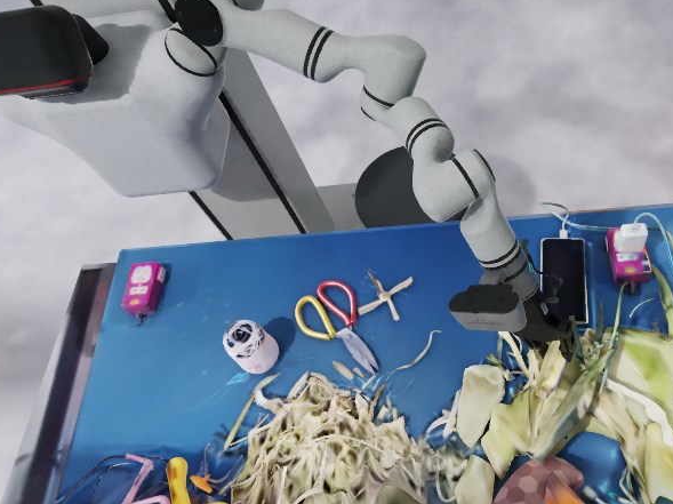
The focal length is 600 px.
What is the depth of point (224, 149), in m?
1.092
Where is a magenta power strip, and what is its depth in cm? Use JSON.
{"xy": [624, 270], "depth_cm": 102.9}
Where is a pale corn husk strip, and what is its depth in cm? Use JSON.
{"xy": [653, 413], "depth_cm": 89.7}
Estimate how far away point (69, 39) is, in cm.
77.4
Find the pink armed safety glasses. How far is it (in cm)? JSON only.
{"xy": [115, 482], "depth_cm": 98.5}
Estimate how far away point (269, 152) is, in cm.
128.8
